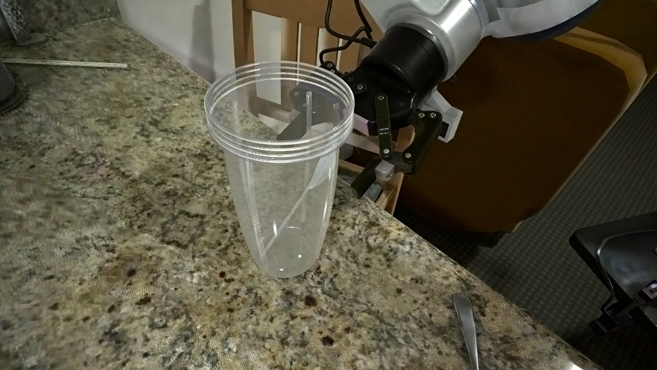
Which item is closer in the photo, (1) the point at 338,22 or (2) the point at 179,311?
(2) the point at 179,311

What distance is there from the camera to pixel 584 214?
5.935 ft

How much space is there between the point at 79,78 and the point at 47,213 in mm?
290

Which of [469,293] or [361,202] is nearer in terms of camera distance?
[469,293]

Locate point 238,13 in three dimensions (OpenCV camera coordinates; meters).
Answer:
(-0.207, -0.395, 0.889)

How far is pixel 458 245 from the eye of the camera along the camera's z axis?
163.6 cm

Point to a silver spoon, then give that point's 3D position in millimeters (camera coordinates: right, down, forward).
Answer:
(469,323), at (128, 126, 350)

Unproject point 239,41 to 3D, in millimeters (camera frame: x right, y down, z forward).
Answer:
(-215, -346, 930)

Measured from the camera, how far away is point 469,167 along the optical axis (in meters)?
1.373

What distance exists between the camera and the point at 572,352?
0.348 meters

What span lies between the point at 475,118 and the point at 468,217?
41.5cm

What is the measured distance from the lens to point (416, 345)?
1.125ft

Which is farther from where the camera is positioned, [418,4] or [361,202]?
[361,202]

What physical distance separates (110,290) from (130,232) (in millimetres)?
68

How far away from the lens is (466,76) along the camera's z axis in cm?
121.3

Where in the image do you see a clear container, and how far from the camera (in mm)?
(273, 124), 340 mm

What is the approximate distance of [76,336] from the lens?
331mm

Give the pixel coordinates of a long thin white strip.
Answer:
(27, 61)

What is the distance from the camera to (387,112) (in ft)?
1.161

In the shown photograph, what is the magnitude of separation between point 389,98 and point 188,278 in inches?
10.27
